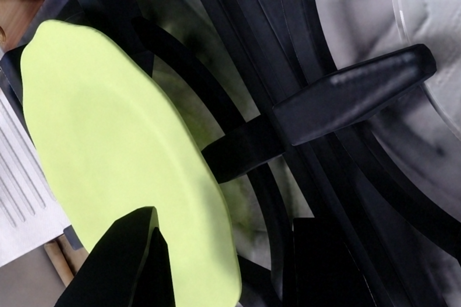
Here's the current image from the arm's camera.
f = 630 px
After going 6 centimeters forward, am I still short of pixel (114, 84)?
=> No.
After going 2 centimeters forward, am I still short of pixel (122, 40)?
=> Yes.
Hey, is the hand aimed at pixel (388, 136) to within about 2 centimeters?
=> No.
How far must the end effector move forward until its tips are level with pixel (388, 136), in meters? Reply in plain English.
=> The fingertips would draw even with pixel (388, 136) after a forward move of 0.011 meters.
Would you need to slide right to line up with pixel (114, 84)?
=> No.
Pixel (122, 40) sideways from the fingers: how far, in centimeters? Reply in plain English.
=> The lateral offset of pixel (122, 40) from the gripper fingertips is 2.8 centimeters to the left.
